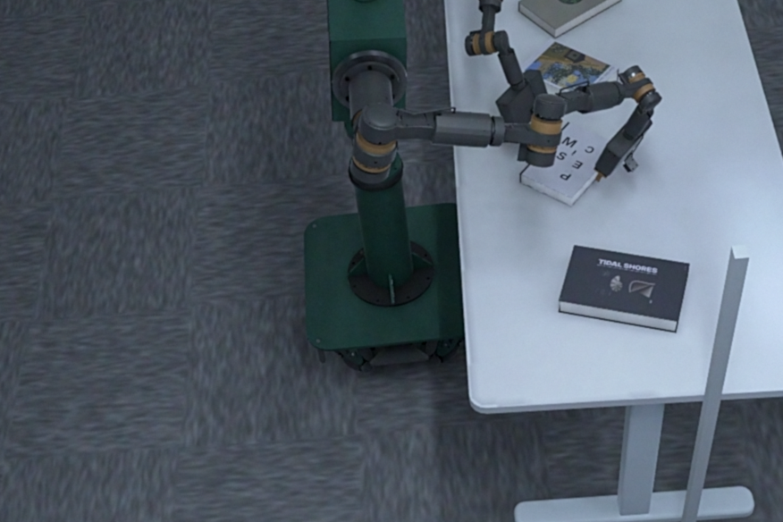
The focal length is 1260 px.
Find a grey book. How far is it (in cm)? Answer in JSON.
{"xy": [550, 4], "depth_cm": 348.5}
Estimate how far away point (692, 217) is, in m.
3.00
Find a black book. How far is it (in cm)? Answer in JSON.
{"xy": [662, 292], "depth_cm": 281.6}
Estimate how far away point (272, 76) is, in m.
4.58
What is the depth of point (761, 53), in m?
4.34
